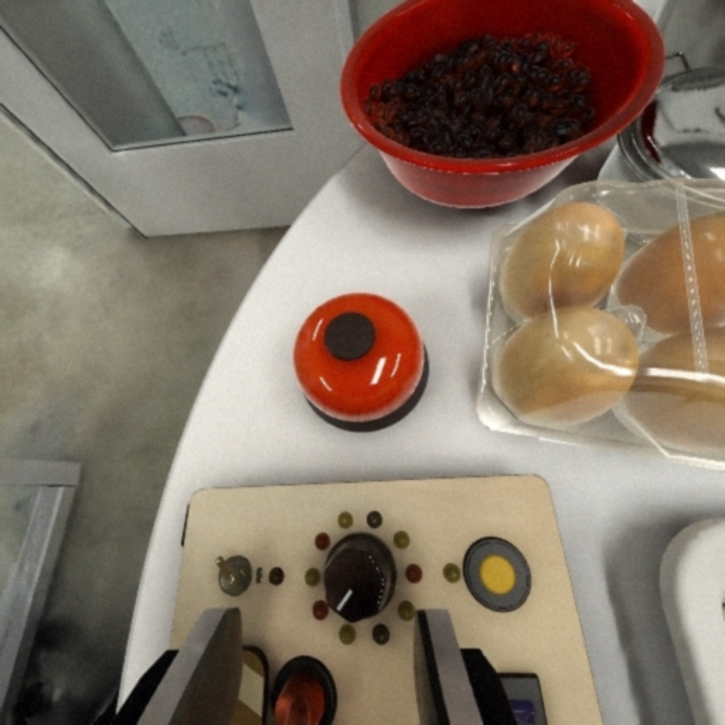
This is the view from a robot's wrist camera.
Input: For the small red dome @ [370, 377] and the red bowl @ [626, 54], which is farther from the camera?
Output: Looks like the red bowl.
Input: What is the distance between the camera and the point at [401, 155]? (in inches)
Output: It's roughly 6.1 inches from the lens.
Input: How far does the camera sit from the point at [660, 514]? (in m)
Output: I'd say 0.139 meters.
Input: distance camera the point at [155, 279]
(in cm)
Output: Maybe 120.8 centimeters.
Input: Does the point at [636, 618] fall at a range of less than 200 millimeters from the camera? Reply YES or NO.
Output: YES
